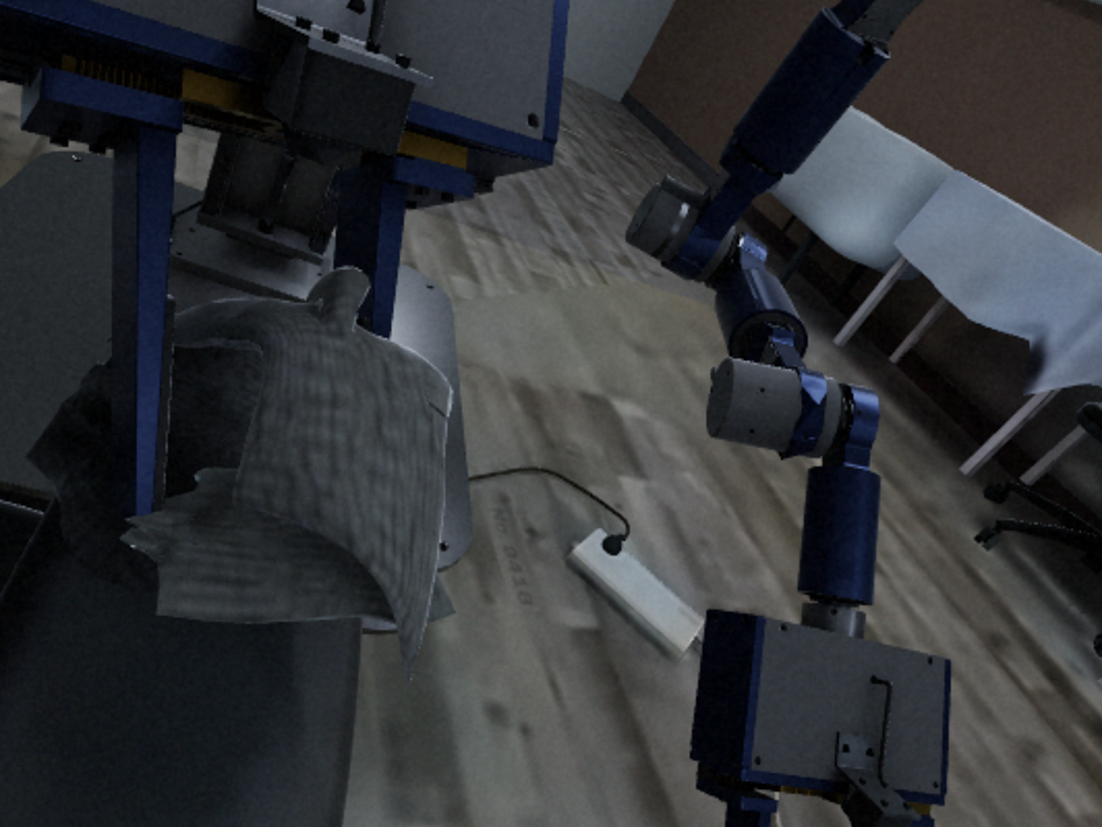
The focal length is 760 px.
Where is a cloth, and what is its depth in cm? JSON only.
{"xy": [324, 454], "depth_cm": 16.4}
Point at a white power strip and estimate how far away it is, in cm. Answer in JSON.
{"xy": [626, 589], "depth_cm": 126.0}
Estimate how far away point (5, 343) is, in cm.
63.3
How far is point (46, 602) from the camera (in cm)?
18.4
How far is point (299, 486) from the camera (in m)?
0.160
